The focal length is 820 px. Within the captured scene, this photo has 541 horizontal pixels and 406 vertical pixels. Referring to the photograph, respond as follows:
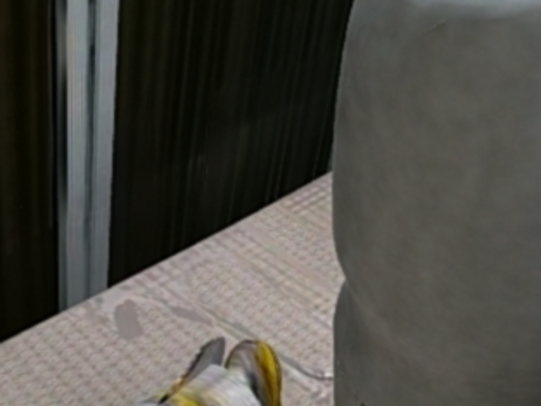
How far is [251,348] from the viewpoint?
17.52 inches

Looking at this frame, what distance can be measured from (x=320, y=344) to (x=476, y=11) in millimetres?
442

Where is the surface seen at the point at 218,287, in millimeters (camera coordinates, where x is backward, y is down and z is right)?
(-595, 62, -38)

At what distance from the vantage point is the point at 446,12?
0.142 m

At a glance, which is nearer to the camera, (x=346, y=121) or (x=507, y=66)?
(x=507, y=66)

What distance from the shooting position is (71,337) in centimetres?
53.1

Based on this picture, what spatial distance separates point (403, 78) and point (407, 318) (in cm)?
5.8

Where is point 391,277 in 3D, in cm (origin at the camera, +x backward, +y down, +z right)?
(-18.2, 1.6, 2.6)

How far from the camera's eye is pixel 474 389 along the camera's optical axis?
0.195 meters

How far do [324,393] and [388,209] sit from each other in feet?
1.225

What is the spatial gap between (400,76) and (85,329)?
42.6 cm

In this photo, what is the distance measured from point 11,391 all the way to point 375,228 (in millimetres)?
373

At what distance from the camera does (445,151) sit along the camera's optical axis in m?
0.154

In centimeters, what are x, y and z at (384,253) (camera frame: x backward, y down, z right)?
(-17.9, 1.1, 2.4)

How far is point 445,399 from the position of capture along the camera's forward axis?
0.202 metres

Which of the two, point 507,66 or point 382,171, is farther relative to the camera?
point 382,171

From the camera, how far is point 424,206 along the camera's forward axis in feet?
0.536

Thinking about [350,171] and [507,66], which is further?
[350,171]

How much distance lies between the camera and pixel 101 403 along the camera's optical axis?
48.9 centimetres

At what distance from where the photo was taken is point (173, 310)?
0.568 m
